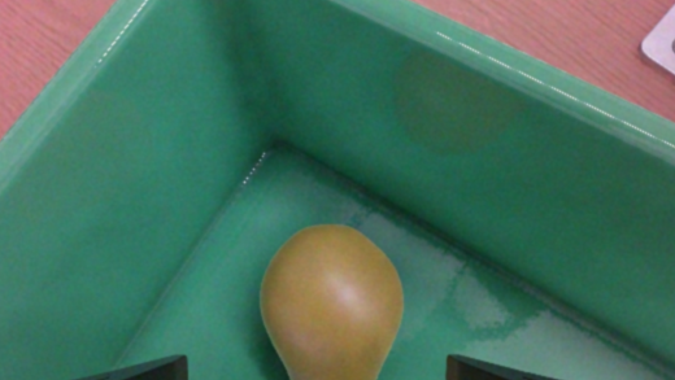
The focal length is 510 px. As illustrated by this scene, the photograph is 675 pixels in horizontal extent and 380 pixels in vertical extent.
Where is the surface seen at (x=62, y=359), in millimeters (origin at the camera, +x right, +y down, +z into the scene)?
(-116, 72, 213)

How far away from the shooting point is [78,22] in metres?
0.309

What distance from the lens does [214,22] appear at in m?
0.193

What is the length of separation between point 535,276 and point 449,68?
134 mm

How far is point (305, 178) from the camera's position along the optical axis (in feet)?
0.904

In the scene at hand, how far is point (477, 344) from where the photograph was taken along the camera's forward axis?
0.826 feet

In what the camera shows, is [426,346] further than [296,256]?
Yes

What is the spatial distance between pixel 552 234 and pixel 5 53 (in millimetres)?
324

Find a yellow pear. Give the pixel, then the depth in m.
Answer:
(331, 340), 0.197 m

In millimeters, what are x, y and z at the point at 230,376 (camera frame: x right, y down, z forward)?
(-53, 92, 249)

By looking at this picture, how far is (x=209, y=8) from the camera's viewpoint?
0.612ft

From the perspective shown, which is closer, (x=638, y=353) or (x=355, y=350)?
(x=355, y=350)

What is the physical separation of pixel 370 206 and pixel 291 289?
0.084 metres

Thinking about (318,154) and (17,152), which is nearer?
(17,152)

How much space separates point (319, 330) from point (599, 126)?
0.119 m

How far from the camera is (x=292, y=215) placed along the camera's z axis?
10.63 inches

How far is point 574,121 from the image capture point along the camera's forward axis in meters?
0.150

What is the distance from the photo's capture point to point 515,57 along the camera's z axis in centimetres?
15.2
